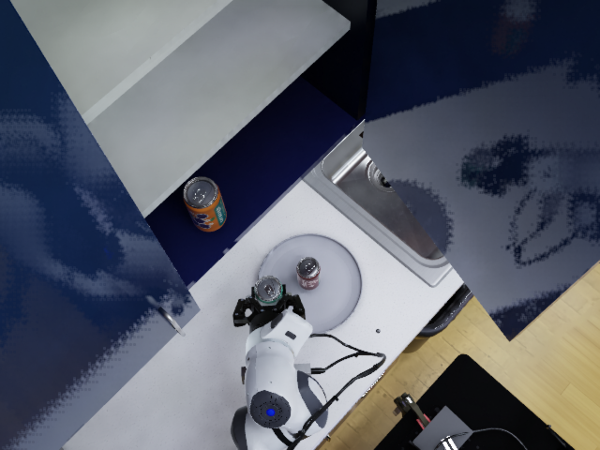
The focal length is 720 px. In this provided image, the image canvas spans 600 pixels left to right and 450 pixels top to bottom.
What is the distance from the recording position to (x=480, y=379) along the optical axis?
181.2 cm

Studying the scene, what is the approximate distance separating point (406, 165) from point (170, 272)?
0.424 meters

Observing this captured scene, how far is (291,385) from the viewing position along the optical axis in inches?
47.52

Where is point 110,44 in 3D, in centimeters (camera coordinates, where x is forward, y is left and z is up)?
(73.7, 19.3, 18.4)

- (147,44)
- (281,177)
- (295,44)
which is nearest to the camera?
(147,44)

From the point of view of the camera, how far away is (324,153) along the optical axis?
1248 millimetres

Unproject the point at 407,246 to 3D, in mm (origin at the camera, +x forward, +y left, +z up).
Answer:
(1867, -277, -54)

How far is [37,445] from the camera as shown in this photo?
3.505 feet

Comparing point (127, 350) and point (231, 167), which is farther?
point (231, 167)

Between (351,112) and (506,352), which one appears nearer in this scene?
(351,112)

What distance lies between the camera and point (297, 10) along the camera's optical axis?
1050 millimetres

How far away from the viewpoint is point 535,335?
2.634 meters

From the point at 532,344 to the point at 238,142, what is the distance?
1.759 metres

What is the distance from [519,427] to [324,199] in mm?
750

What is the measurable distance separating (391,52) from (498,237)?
296 mm

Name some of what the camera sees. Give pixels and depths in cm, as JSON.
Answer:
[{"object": "orange soda can", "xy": [201, 197], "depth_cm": 110.9}]

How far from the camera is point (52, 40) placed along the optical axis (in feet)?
2.432

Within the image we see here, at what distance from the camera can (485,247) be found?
3.515ft
